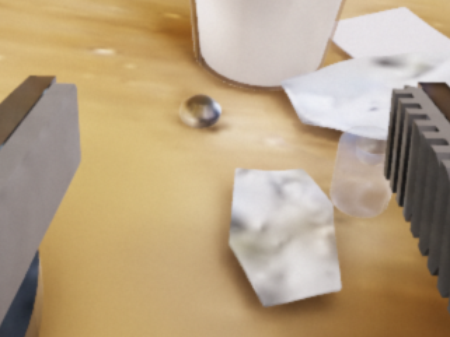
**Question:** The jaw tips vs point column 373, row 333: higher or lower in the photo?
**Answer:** Higher

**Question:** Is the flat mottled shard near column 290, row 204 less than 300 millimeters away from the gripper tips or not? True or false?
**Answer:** True

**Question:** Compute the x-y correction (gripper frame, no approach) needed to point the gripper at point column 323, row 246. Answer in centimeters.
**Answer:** Right 3.0 centimeters; down 8.6 centimeters

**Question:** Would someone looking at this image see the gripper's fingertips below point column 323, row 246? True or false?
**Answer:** False

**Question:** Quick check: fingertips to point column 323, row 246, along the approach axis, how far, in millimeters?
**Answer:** 121 millimeters

